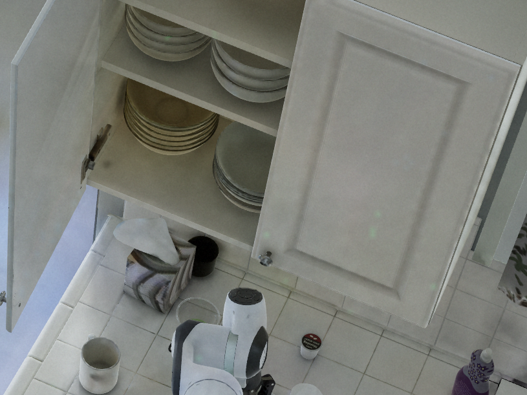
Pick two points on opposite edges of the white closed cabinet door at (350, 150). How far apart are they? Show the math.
Actual size ≈ 36.9 cm
Endpoints: (279, 124), (474, 195)
Size in pixels = √((474 - 279)² + (195 - 124)²) = 208 px
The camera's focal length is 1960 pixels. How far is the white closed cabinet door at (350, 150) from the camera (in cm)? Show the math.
Distance from the camera = focal length × actual size / size in pixels = 1960 × 36.9 / 208 = 347.7 cm
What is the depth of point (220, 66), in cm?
352.7
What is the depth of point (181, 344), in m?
3.787
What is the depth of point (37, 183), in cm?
346.7
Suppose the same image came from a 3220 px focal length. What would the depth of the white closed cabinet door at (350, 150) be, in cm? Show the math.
Distance from the camera = focal length × actual size / size in pixels = 3220 × 36.9 / 208 = 571.2 cm
